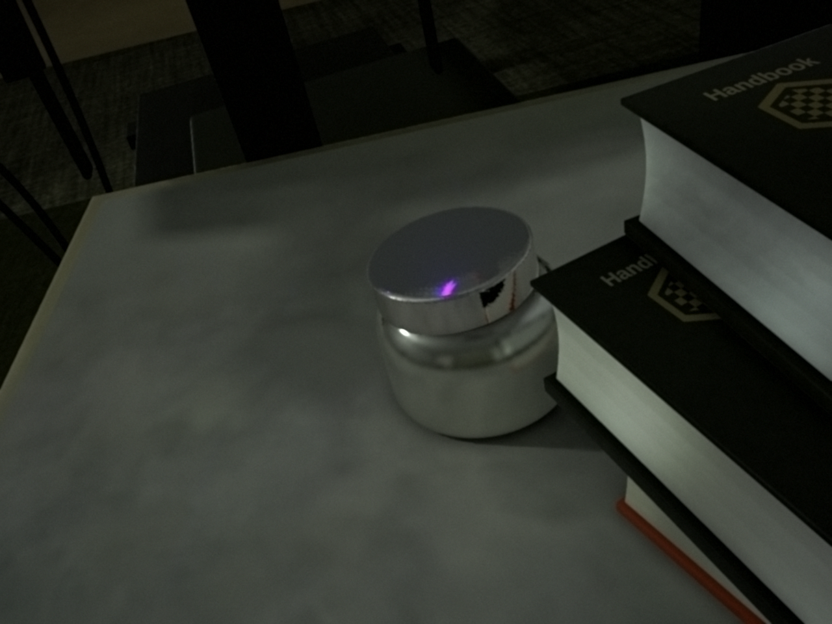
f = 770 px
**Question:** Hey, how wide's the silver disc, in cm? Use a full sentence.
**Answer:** For the silver disc, the width is 6.0 centimeters.

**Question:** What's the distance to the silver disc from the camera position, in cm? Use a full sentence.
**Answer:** The distance between the lens and the silver disc is 26.1 centimeters.

